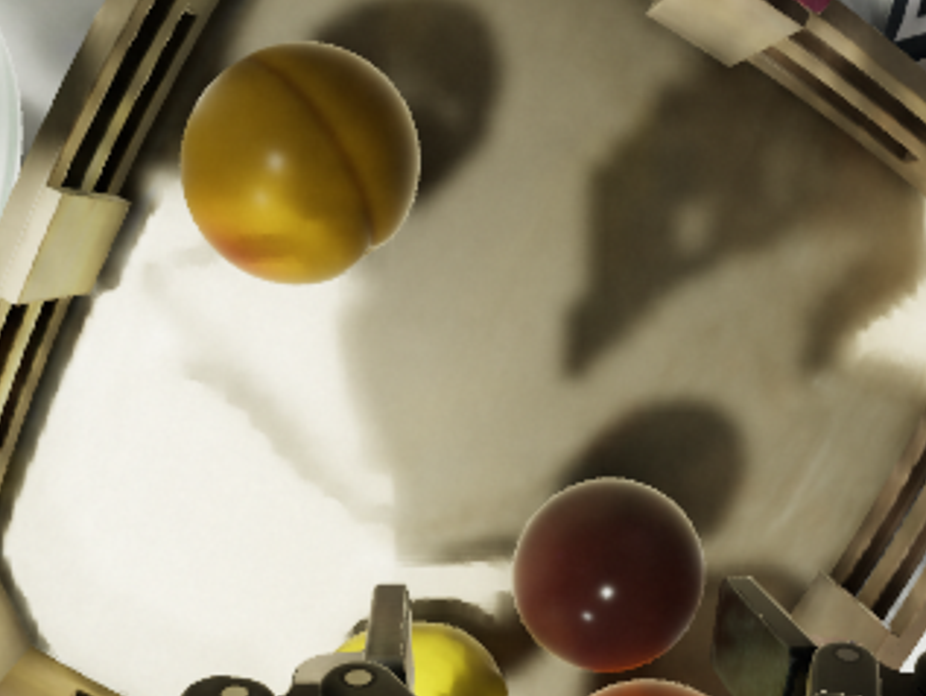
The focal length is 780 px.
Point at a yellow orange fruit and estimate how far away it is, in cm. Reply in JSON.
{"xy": [305, 168], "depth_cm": 16.0}
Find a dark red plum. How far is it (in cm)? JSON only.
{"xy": [614, 542], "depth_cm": 19.1}
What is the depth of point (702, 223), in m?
0.22
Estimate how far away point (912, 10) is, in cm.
18.9
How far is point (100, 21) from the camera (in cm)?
16.0
